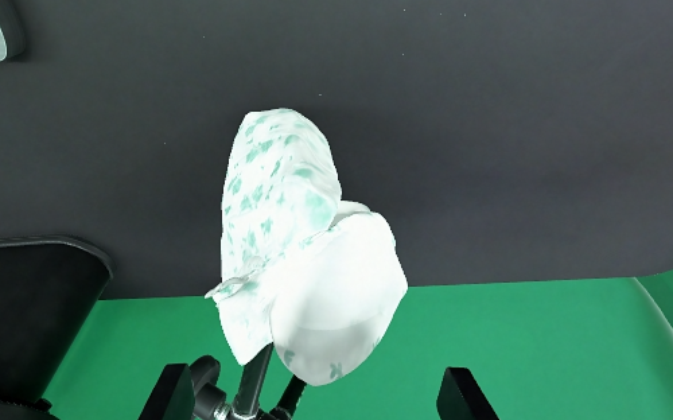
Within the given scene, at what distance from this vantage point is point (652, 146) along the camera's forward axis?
354mm

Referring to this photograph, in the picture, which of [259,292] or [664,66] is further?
[664,66]

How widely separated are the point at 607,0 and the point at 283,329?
0.34 m

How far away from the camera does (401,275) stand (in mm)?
164

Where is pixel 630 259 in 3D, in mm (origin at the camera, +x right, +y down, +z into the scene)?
(443, 78, 501)

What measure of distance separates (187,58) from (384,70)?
0.17m

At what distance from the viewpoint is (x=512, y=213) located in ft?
1.34

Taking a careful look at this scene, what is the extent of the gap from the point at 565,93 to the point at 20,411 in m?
0.59

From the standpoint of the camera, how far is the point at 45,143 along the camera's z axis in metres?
0.27

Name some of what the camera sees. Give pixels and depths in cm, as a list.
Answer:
- white cloth [279,212]: 15.9 cm

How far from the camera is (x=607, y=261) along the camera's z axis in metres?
0.50

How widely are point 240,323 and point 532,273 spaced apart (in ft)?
1.67

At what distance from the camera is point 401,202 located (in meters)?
0.38

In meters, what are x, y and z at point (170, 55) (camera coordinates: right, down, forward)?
(-0.145, -0.132, 0.234)

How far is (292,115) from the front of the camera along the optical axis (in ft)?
0.72

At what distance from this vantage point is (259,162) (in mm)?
199

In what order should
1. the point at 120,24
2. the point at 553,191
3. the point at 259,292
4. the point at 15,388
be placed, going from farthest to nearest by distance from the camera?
the point at 553,191 → the point at 15,388 → the point at 120,24 → the point at 259,292

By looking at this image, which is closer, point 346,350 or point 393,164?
point 346,350
